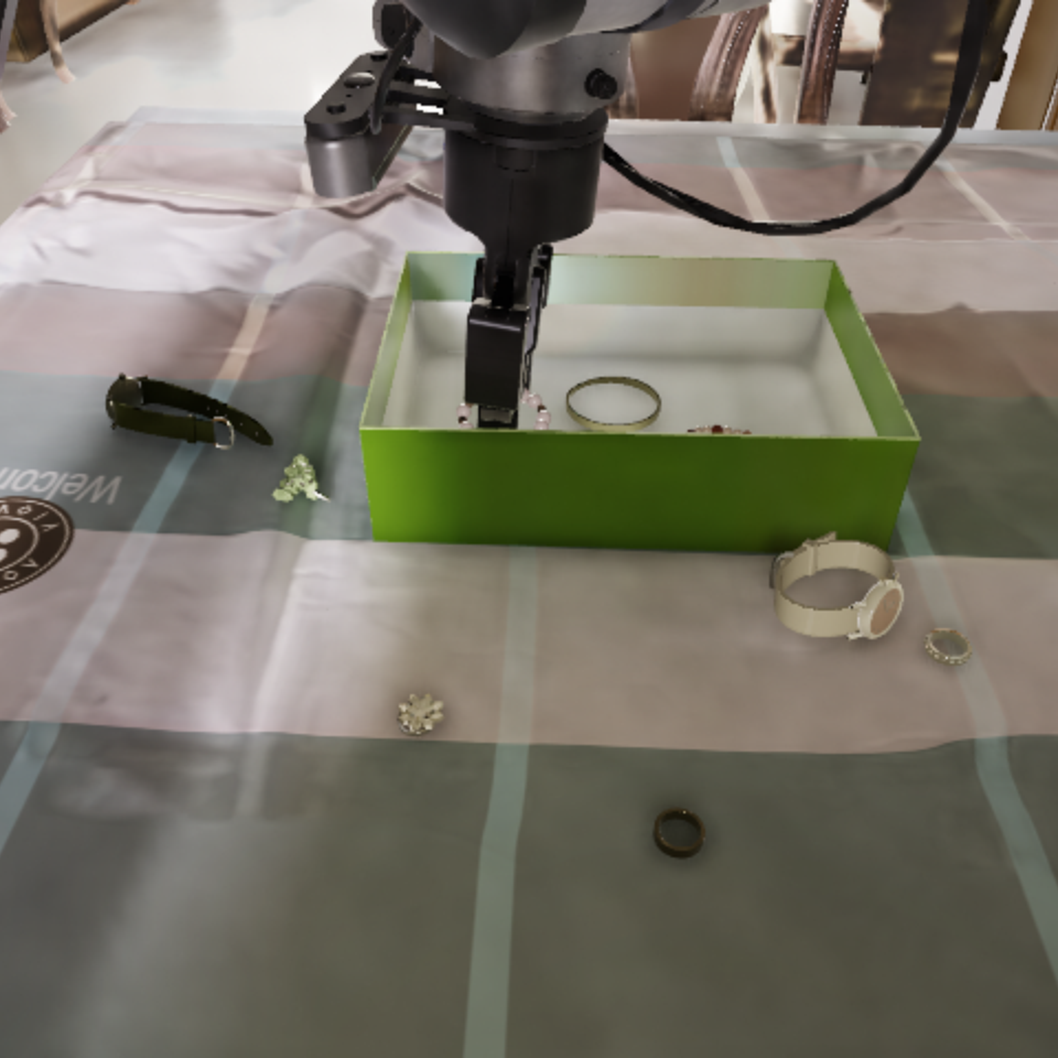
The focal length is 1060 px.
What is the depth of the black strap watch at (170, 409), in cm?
62.3
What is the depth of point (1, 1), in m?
0.454
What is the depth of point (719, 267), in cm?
67.5
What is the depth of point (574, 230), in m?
0.500
